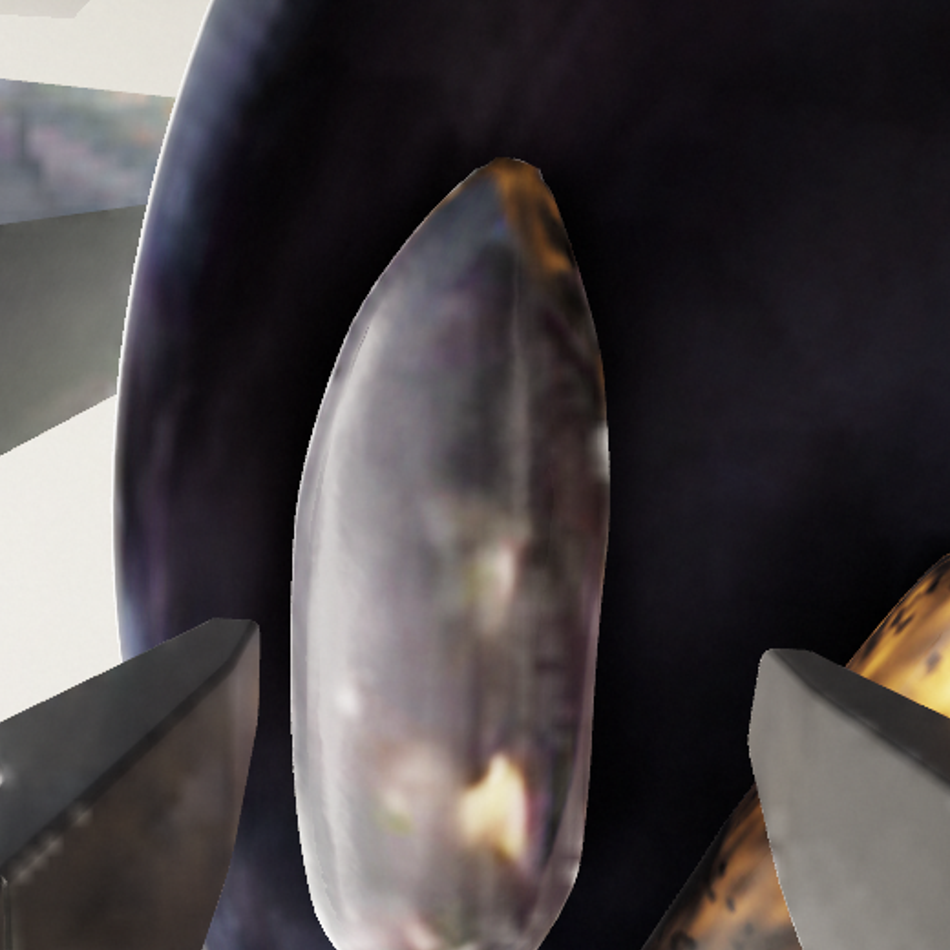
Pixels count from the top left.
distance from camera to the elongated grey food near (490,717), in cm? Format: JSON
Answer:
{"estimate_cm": 11.9}
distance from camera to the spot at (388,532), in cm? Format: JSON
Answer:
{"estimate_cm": 11.3}
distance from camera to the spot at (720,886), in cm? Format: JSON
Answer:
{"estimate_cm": 13.5}
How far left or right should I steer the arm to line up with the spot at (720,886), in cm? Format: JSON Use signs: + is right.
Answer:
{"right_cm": 2.5}
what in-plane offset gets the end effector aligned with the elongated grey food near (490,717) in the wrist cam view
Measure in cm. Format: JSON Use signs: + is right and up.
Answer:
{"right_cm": -0.1, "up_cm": -0.6}
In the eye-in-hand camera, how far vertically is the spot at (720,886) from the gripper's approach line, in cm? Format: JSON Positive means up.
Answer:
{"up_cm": -3.3}
